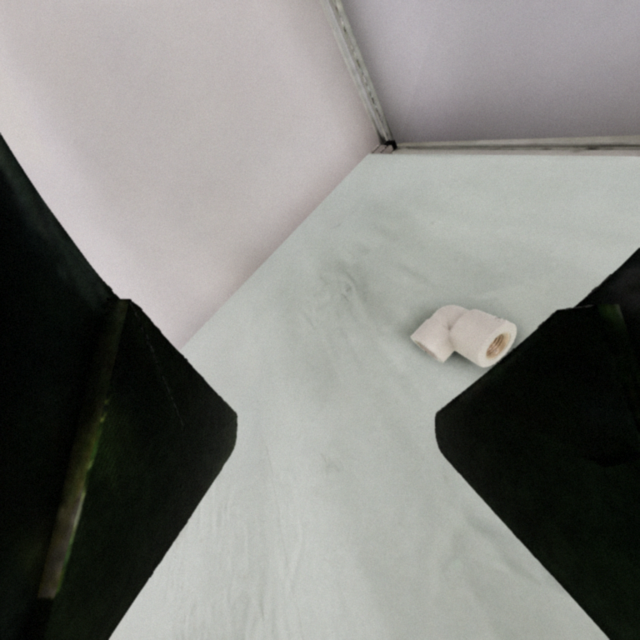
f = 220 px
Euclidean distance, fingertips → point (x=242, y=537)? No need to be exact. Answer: 25 cm
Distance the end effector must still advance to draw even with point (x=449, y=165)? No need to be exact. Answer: 24 cm
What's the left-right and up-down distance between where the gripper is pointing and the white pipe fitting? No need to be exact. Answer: right: 10 cm and up: 2 cm
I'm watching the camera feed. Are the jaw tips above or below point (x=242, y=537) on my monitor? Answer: above
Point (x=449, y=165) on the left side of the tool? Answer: no
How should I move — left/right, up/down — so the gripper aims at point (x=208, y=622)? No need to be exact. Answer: left: 11 cm and down: 25 cm
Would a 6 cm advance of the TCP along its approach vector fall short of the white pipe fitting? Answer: yes
